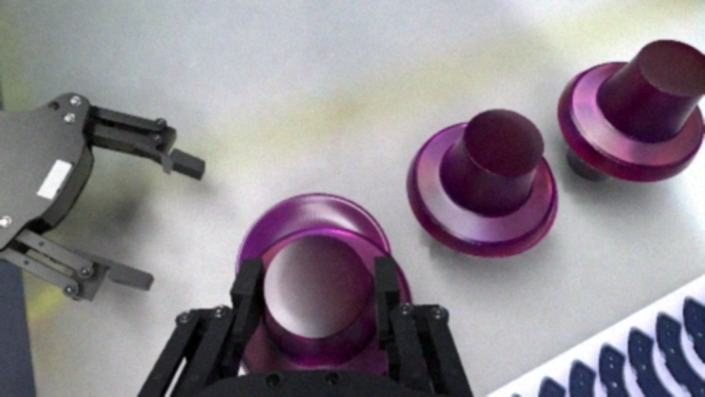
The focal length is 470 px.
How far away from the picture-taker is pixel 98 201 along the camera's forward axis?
0.302 m

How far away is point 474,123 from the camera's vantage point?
215mm

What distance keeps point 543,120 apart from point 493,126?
0.134 m

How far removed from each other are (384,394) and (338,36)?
0.304m

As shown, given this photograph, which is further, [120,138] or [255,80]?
[255,80]

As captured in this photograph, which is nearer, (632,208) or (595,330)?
(595,330)

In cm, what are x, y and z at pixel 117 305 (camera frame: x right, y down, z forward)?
(-13.8, 6.3, 27.3)

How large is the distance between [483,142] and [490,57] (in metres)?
0.170

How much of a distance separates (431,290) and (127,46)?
293 millimetres

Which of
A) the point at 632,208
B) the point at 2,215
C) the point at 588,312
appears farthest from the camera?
the point at 632,208

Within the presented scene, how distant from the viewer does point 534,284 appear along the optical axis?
0.907 ft

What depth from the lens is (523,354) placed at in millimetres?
259

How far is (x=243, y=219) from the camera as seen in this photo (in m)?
0.296

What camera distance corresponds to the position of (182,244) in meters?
0.289

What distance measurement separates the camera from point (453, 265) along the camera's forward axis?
282mm

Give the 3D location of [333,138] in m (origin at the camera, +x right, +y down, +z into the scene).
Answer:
(-0.013, -0.041, 0.322)

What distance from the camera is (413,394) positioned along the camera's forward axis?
0.113 metres
